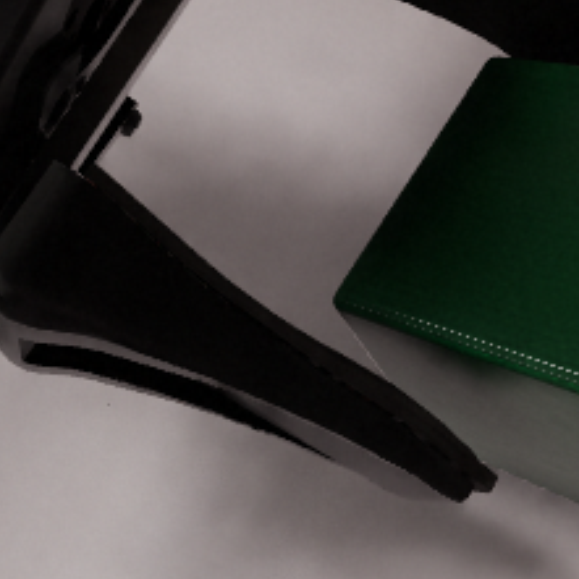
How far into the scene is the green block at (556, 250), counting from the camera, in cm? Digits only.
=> 13.6
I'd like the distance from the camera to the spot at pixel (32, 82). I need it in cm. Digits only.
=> 13.0
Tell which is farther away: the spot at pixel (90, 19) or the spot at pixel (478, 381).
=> spot at pixel (90, 19)
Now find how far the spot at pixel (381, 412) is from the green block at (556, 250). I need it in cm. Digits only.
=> 3.1
